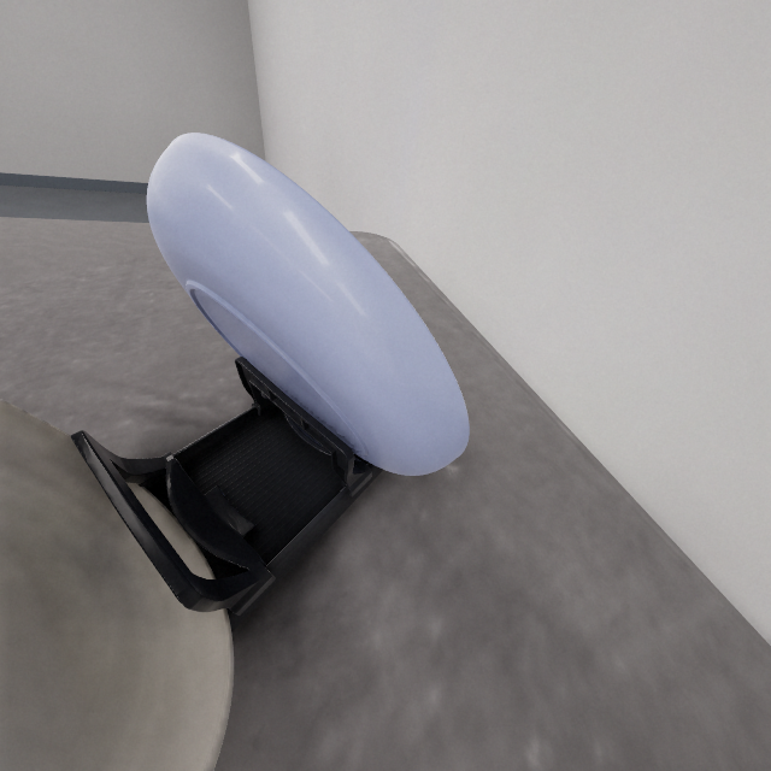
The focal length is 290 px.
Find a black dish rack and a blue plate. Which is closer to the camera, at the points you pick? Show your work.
Black dish rack: at (288, 504), depth ~ 19.1 cm
Blue plate: at (255, 260), depth ~ 7.6 cm
Depths: 7.6 < 19.1
Answer: blue plate
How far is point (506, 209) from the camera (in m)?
0.34
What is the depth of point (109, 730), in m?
0.09
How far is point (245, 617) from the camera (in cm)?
15.2
